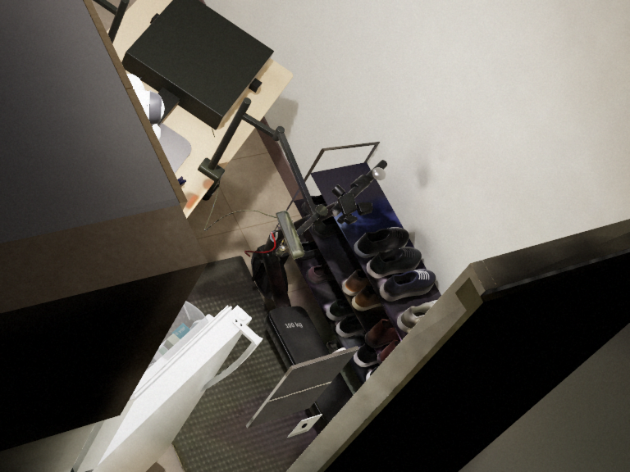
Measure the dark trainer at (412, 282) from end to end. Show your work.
True span: about 23.7 cm
Endpoints: (379, 290), (436, 278)
Apparent span = sqrt((436 - 379)^2 + (290 - 278)^2) = 58 px
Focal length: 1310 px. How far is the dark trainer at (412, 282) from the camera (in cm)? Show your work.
Distance from the camera = focal length * true span / apparent span = 1310 * 23.7 / 58 = 535.3 cm
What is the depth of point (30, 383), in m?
2.72
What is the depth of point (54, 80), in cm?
269.1
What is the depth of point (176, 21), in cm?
512.2
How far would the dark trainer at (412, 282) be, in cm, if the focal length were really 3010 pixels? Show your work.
Distance from the camera = focal length * true span / apparent span = 3010 * 23.7 / 58 = 1229.9 cm
